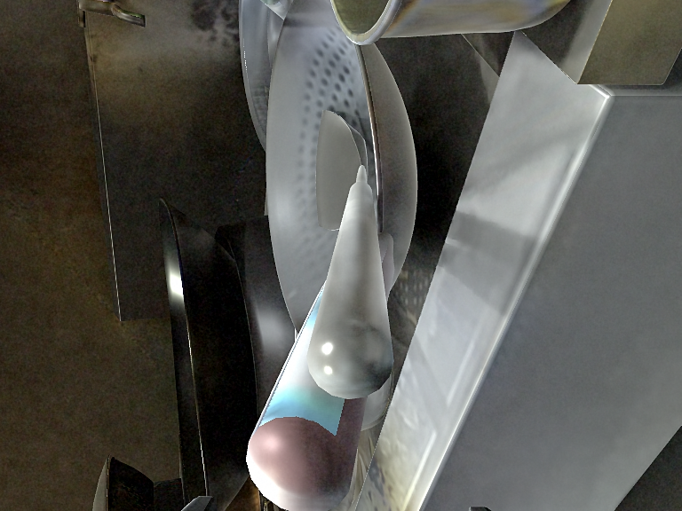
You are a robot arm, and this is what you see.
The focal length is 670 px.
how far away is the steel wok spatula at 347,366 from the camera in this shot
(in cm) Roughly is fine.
15 centimeters.

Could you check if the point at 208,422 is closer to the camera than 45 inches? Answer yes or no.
Yes.

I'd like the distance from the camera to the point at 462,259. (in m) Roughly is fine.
0.38 meters.

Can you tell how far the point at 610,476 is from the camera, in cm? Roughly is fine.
52 centimeters.

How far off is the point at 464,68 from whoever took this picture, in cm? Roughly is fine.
44 centimeters.

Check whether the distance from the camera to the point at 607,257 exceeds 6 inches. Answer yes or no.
Yes.

